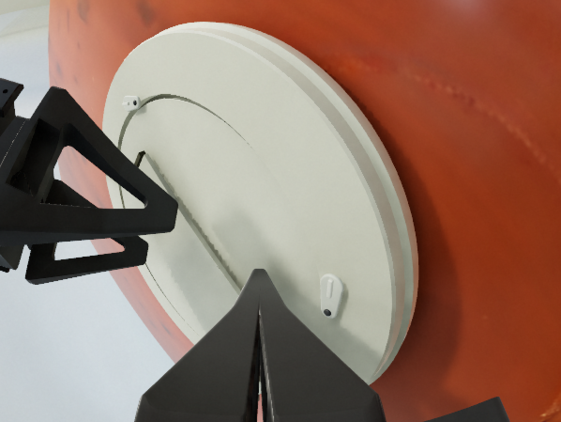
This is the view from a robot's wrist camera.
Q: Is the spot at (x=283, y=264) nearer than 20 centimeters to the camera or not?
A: yes
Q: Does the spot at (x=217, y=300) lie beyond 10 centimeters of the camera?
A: yes
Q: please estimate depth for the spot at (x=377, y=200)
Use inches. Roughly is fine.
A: 3 inches
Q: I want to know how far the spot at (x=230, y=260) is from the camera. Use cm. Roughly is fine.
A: 13 centimeters
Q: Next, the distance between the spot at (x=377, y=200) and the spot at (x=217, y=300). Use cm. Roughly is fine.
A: 11 centimeters
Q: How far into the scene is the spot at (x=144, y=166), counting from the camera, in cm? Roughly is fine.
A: 15 centimeters
